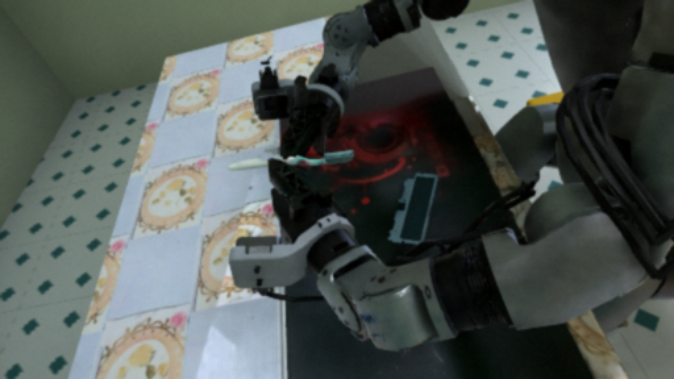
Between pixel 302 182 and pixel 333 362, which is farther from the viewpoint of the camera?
pixel 333 362

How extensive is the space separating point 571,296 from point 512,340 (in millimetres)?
206

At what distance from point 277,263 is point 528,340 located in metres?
0.275

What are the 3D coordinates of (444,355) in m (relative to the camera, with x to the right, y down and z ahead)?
(0.113, 0.175, 0.456)

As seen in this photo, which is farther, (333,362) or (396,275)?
(333,362)

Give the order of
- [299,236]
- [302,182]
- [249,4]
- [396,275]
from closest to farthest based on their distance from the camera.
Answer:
[396,275], [299,236], [302,182], [249,4]

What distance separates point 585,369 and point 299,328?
29.9 centimetres

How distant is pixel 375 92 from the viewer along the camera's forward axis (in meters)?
0.779

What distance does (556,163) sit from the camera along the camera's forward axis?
66.3cm

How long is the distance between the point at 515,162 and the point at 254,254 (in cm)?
46.5

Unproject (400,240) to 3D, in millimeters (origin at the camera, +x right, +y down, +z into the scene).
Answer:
(82, 65, 559)

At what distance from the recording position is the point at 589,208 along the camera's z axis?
0.863 feet

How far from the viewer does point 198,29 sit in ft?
7.235

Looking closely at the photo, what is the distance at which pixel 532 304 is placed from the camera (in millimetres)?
277

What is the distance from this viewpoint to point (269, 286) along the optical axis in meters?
0.409

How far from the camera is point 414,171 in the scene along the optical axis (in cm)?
63.5

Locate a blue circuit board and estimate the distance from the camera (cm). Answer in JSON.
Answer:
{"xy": [421, 205], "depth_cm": 58.7}

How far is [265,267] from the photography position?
388mm
